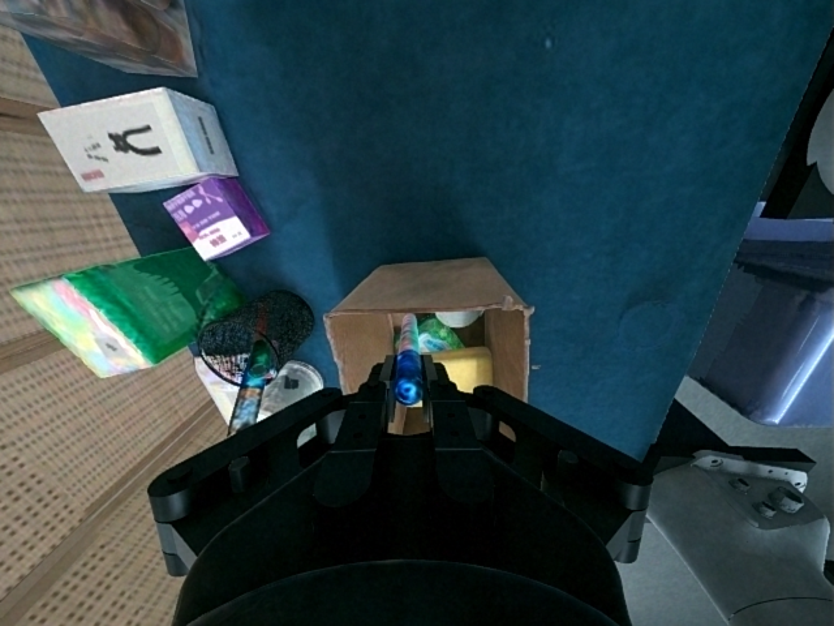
Distance of the black pen cup @ [296, 321] from the lens?
31.1 centimetres.
I'd like to know which is nearer the camera: the white box @ [151, 129] or the purple small box @ [202, 221].
The white box.
width of the white box @ [151, 129]?
9.7 centimetres.
Would you say the purple small box @ [202, 221] is wider than 5 centimetres?
Yes.
Quick check: how far is the marker @ [407, 333] from the purple small box @ [202, 221]?
25.6 centimetres.
